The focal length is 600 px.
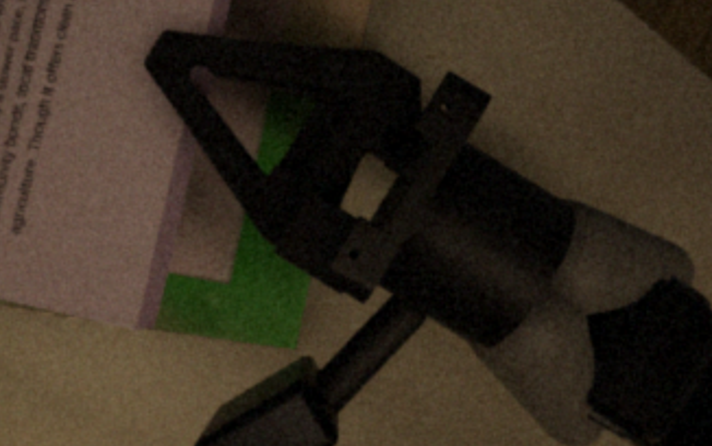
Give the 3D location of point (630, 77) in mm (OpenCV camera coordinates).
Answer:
(230, -124, 513)

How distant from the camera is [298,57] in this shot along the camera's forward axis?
0.19 meters

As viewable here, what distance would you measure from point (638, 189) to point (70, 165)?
0.47 m

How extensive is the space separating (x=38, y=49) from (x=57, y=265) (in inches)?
2.96

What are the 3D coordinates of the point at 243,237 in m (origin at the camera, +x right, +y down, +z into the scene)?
(-0.071, 0.008, 0.371)

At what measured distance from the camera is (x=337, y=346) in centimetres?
44.4

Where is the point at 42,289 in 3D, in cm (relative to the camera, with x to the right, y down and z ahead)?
(-10.8, 2.3, 20.1)

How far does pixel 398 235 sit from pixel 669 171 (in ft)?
1.50

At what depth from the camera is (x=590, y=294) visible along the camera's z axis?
0.19 metres

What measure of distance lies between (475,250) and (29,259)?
14.9 cm

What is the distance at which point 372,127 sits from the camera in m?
0.18

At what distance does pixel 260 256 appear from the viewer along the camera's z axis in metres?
0.37

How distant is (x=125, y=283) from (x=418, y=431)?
1.064 feet

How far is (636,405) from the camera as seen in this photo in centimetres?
20.8

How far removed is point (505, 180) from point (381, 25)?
0.29m

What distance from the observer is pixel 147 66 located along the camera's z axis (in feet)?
0.64

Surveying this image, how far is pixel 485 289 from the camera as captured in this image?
0.18 metres

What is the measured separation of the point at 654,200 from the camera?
0.53m
